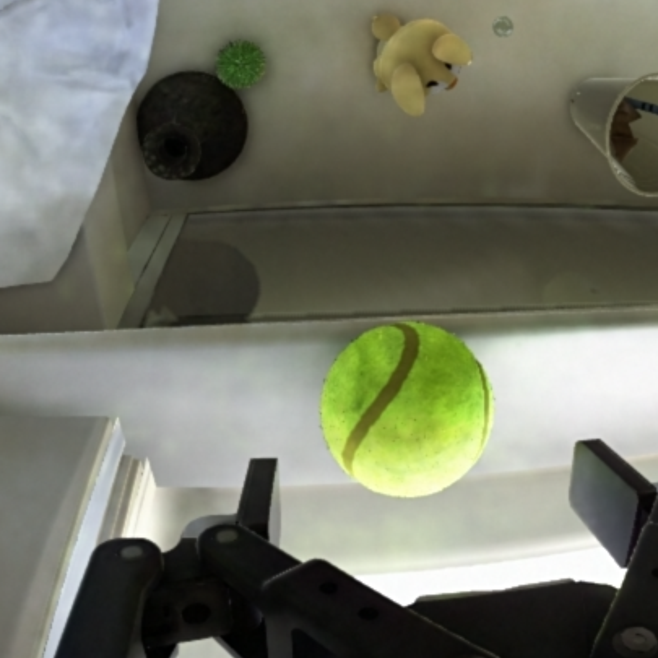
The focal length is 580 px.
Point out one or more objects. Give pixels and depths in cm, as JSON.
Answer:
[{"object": "black round-based holder", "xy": [189, 137], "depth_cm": 37.4}, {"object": "tennis ball", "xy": [397, 426], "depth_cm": 18.0}, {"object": "yellow bunny toy", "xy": [423, 43], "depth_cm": 34.5}]

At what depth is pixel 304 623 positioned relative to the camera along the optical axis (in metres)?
0.081

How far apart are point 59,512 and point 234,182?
0.347m

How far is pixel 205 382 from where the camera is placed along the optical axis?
0.792 ft

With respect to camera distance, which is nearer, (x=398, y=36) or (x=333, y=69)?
(x=398, y=36)

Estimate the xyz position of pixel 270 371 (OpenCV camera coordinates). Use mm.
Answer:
(-24, 17, 240)

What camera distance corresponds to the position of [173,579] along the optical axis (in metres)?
0.101

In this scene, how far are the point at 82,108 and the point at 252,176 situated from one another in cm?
25.1

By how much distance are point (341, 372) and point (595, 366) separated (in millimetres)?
128

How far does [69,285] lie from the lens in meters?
0.295

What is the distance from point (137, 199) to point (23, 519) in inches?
12.41

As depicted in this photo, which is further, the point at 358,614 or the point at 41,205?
the point at 41,205

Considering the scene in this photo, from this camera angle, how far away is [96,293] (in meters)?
0.299

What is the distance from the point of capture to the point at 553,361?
0.244 metres

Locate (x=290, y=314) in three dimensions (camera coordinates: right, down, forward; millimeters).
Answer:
(-23, -9, 342)

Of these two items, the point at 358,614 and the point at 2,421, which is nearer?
the point at 358,614

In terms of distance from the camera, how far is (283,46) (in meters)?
0.426

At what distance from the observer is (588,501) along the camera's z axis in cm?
14.4
